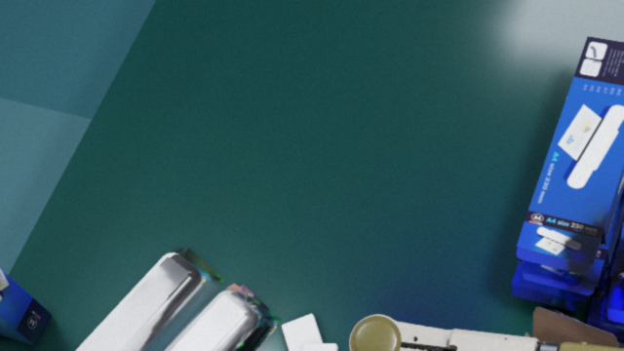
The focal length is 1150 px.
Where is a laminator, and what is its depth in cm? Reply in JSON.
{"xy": [161, 321], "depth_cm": 221.6}
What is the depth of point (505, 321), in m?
2.090
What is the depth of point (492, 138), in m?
2.289
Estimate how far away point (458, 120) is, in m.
2.330
